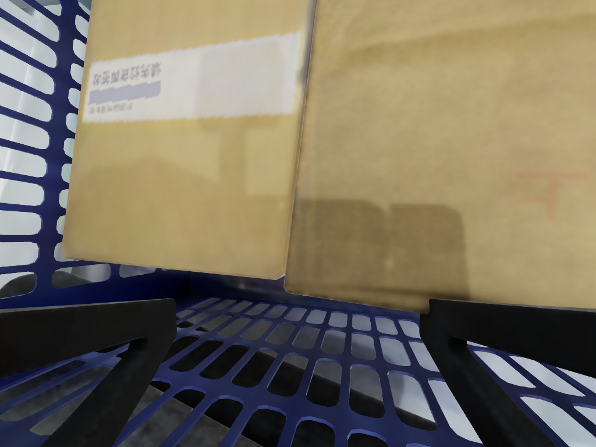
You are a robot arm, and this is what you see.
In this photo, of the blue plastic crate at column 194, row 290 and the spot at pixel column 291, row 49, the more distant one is the blue plastic crate at column 194, row 290.
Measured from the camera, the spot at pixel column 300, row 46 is 10.8 cm away.
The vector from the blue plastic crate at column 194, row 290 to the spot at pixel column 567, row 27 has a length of 34.2 cm.
